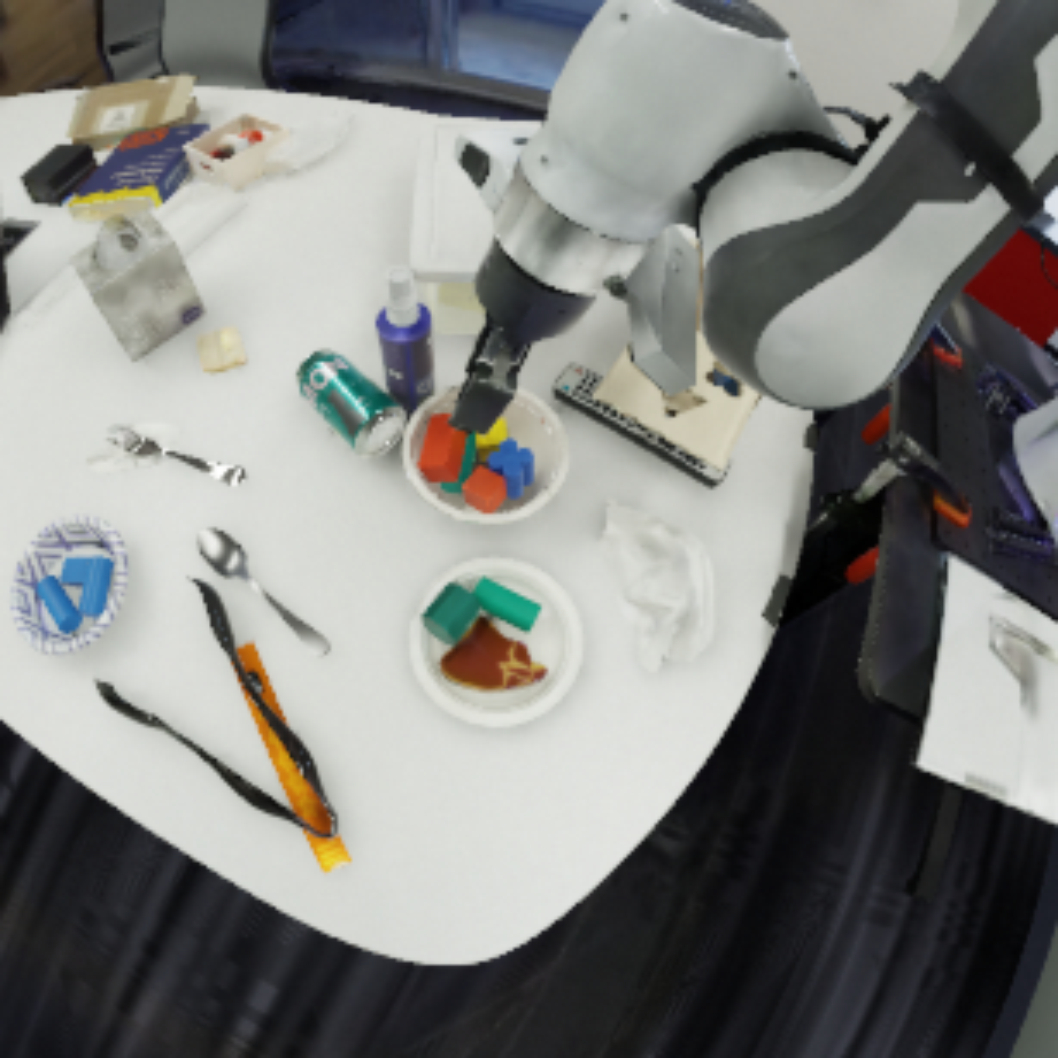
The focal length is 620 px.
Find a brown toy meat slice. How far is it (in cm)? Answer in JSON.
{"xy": [470, 659], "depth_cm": 52.5}
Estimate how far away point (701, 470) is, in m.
0.59
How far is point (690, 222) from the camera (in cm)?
27.3
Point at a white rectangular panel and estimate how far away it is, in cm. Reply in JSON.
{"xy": [1025, 725], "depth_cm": 34.5}
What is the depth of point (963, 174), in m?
0.12
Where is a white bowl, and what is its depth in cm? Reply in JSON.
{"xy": [549, 466], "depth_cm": 57.3}
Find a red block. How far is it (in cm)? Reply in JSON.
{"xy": [439, 460], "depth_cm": 55.0}
